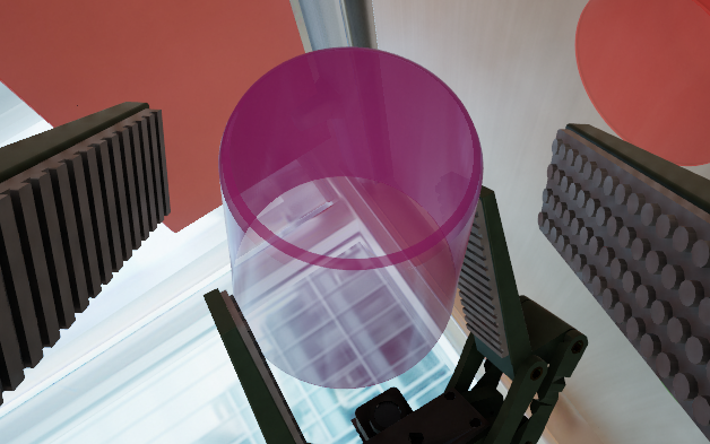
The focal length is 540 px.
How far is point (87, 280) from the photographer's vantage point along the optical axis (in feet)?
0.261

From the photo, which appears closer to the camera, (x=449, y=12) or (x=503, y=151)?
(x=449, y=12)

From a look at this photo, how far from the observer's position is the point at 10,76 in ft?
1.731

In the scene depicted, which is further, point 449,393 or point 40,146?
point 449,393

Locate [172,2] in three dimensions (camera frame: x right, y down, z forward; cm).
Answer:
(-19.1, -23.0, 56.8)

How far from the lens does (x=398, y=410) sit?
0.244 meters

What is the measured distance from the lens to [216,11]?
23.94 inches

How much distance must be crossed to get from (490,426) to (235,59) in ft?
1.910

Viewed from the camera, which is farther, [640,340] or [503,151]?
[503,151]

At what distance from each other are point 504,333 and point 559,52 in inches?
10.44

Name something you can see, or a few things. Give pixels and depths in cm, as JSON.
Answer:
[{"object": "purple plastic cup", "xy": [363, 158], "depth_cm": 11.1}]

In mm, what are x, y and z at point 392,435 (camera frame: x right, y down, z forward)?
(15, 85, 212)

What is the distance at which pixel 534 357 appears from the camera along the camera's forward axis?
199 millimetres

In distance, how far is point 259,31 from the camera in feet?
2.180

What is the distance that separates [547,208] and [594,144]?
0.019 meters

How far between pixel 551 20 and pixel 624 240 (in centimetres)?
33.9

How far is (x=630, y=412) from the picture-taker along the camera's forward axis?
2.128 feet

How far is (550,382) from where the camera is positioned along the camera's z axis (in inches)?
8.09
